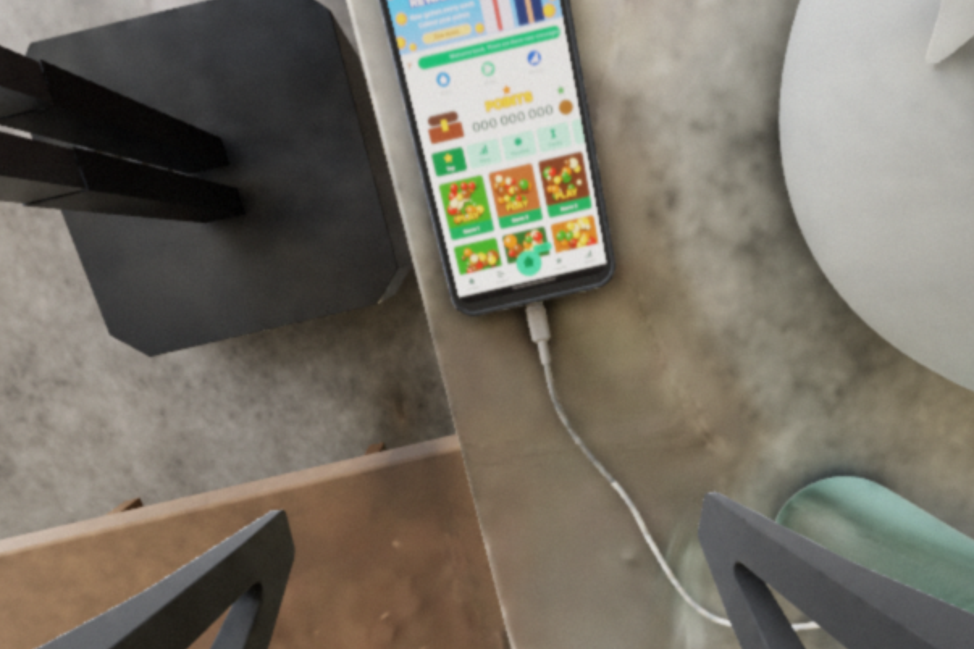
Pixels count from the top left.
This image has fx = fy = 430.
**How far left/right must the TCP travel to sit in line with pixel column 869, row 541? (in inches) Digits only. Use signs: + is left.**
-6.7

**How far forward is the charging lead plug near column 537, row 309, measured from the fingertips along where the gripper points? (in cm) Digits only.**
11.7

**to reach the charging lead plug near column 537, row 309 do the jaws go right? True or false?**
true

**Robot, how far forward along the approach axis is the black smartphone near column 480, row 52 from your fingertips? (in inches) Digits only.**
5.3

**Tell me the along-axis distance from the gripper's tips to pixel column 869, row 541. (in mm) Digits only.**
64

